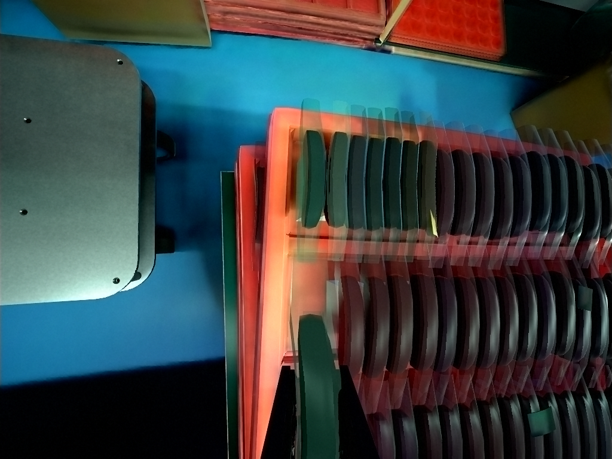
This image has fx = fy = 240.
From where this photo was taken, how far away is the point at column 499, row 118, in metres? Approximately 1.153 m.
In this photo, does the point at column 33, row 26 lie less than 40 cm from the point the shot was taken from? No.
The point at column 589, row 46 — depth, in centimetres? Approximately 108.4 cm.
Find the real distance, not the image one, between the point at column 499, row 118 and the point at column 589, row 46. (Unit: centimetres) Approximately 45.5 cm.
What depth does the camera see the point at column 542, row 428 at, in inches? Approximately 8.9 in.
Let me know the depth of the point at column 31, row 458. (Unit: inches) Approximately 28.4 in.
